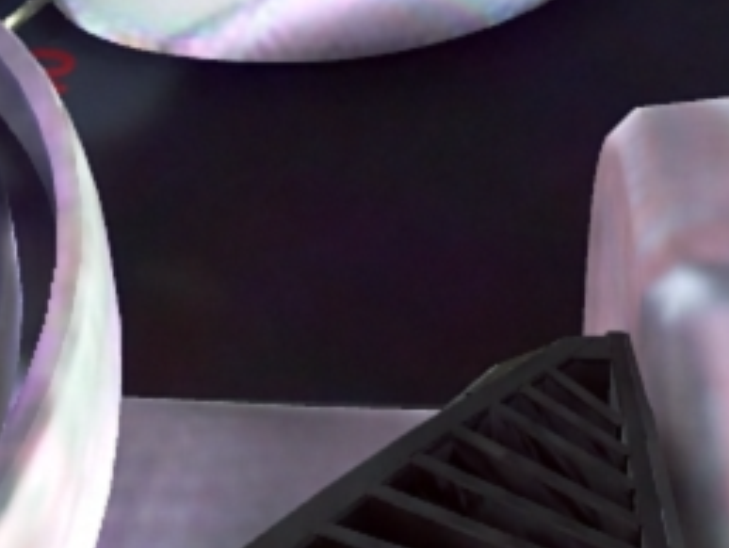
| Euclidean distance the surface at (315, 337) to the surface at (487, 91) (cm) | 6.7 |
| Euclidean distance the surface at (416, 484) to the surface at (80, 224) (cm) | 3.1 |
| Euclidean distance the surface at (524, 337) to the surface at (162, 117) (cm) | 8.1 |
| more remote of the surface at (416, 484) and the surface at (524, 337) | surface at (524, 337) |
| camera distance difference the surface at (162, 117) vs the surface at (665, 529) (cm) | 21.2 |
